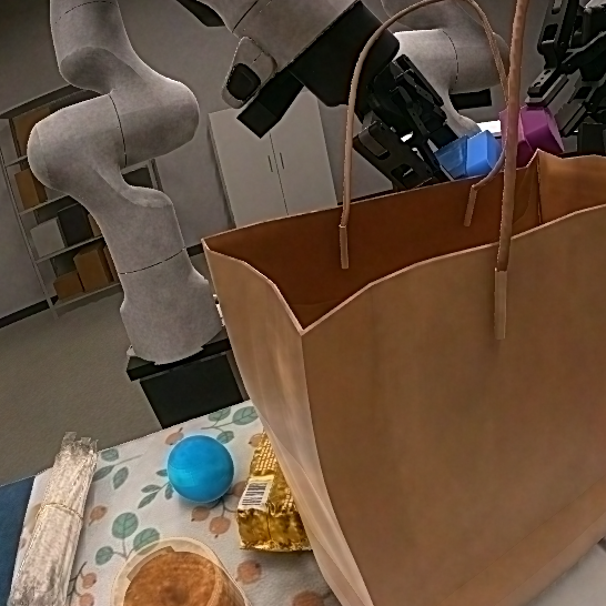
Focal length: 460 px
Q: Estimate depth: the brown paper bag near (423, 362).
1. 421 millimetres
2. 125 millimetres
3. 229 millimetres
4. 68 millimetres
A: 2.
Q: Which of point (138, 345) and the blue round toy near (201, 460) is at the front, depth-wise?
1. the blue round toy near (201, 460)
2. point (138, 345)
A: 1.
Q: Say which is more distant from the camera: point (521, 393) or point (285, 496).
1. point (521, 393)
2. point (285, 496)
A: 2.
Q: Which sits in front relative to the camera, the straws near (49, 535) or point (178, 343)?
1. the straws near (49, 535)
2. point (178, 343)
A: 1.
Q: Tell me how far into the scene point (599, 416) sits, measured from the camera.
1. 178 millimetres
2. 103 millimetres
3. 532 millimetres
4. 307 millimetres
A: 1.
Q: How far away from the viewer does point (543, 187) sit?
1. 662 millimetres
2. 152 millimetres
3. 406 millimetres
4. 249 millimetres
A: 4.
Q: Where along the depth axis is point (144, 531), counting from the camera?
1. 377 millimetres
2. 251 millimetres
A: 1.
